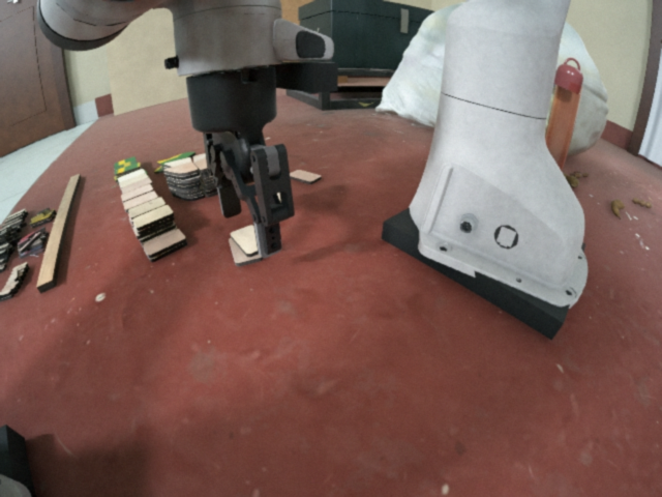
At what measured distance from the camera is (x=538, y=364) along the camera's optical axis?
196 millimetres

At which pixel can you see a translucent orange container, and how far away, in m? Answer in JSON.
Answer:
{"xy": [554, 135], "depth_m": 0.506}

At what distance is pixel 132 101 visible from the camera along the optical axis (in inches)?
49.72

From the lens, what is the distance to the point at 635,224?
1.303ft

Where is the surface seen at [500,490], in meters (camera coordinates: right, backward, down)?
(0.101, -0.125, 0.145)

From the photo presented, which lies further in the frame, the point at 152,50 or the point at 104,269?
the point at 152,50

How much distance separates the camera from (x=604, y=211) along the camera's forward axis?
426 mm

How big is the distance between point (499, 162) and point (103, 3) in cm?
30.0

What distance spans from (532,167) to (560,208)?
43 mm

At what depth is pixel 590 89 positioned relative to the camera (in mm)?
468

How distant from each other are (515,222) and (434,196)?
3.05 inches

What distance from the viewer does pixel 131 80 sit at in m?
1.21

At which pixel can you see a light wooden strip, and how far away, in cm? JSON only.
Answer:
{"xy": [54, 254], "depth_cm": 28.3}

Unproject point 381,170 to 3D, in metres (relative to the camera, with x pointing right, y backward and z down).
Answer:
(0.083, -0.497, -0.130)

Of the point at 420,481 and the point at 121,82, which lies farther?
the point at 121,82

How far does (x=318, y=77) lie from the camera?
8.73 inches

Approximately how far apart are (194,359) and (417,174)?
428 mm

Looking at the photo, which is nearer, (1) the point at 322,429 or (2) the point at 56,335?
(1) the point at 322,429

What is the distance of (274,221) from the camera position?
0.756 feet
